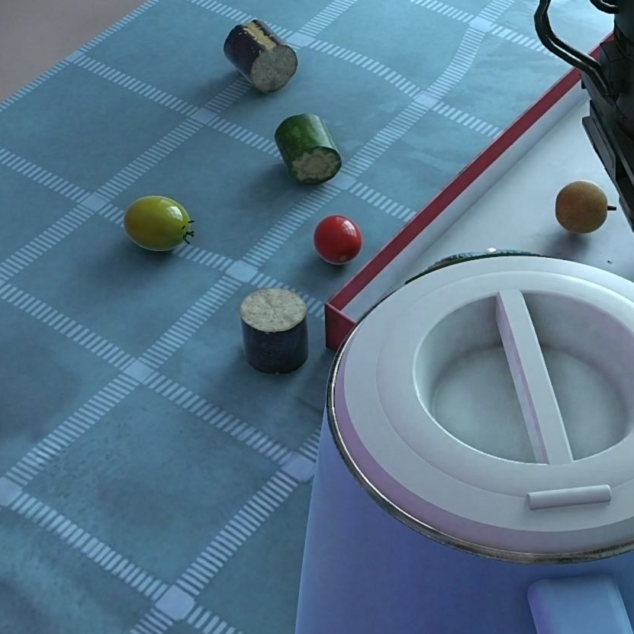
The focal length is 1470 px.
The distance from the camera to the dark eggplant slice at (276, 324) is 27.8 inches.
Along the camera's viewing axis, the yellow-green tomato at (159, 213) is 30.4 inches out.
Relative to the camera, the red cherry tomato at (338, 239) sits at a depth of 30.1 inches.
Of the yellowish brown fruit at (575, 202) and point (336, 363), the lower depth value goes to point (336, 363).
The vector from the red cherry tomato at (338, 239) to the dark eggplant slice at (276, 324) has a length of 3.1 inches.
